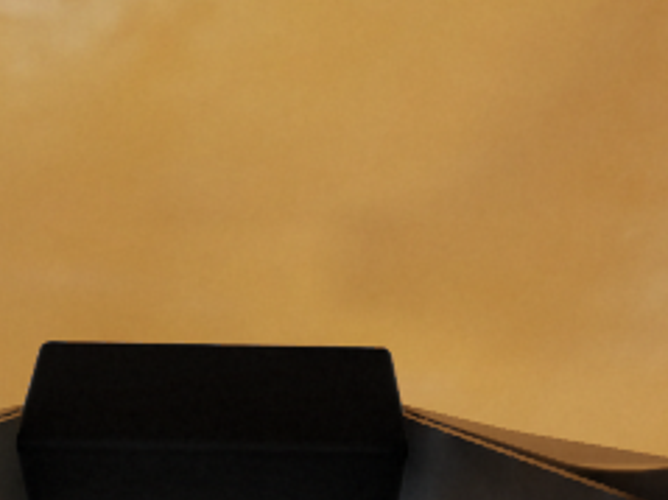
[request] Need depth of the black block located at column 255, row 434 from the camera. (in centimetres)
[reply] about 10.7 cm
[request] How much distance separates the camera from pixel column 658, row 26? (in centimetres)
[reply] about 16.4 cm
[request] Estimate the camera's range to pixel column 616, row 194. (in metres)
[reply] about 0.185 m
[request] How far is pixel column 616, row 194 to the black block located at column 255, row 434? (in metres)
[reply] about 0.110 m
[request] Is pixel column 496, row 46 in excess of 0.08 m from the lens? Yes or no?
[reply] yes
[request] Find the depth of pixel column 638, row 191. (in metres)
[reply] about 0.186 m
